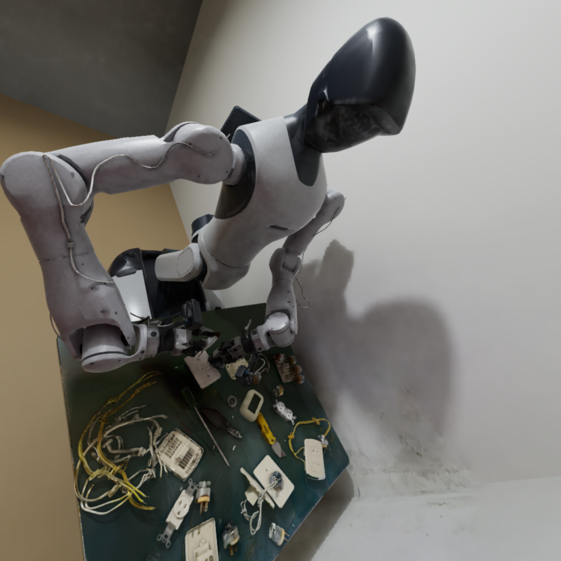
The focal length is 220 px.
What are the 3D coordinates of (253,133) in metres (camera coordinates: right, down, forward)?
(-0.066, -0.355, 0.539)

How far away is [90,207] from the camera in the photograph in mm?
456

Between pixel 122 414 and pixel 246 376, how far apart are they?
324 mm

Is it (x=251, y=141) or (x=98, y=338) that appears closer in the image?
(x=98, y=338)

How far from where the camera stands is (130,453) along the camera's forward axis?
21.27 inches

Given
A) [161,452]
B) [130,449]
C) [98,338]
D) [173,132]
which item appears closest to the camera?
[98,338]

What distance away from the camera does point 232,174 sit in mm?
547

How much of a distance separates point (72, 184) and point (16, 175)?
0.206ft

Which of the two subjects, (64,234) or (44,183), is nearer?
(44,183)

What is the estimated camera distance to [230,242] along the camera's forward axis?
0.752 m

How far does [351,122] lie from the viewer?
46.3 cm

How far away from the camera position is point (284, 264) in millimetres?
895

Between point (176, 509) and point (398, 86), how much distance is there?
996mm

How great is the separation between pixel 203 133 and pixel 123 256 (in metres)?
1.054

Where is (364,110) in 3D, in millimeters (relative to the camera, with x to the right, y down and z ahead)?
(163, -331, 434)

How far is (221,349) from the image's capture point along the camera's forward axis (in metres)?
0.710

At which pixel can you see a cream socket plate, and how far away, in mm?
(256, 491), 602 mm

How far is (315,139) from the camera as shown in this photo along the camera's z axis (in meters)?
0.533

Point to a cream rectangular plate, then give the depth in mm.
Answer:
[200, 536], 525 mm
